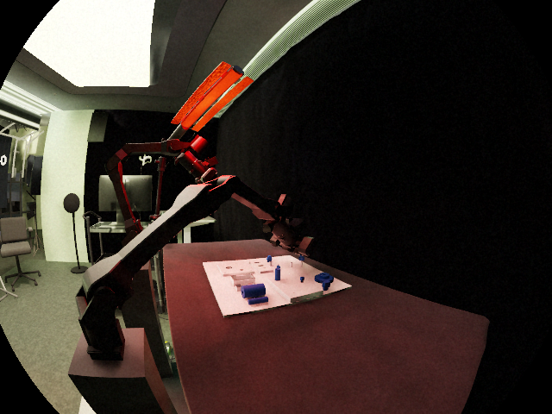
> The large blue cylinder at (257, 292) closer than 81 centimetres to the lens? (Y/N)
Y.
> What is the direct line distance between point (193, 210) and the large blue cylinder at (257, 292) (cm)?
26.7 centimetres.
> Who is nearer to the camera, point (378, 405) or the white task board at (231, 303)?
Point (378, 405).
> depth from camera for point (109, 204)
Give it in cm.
142.8 centimetres.
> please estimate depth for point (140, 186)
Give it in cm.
157.8 centimetres.
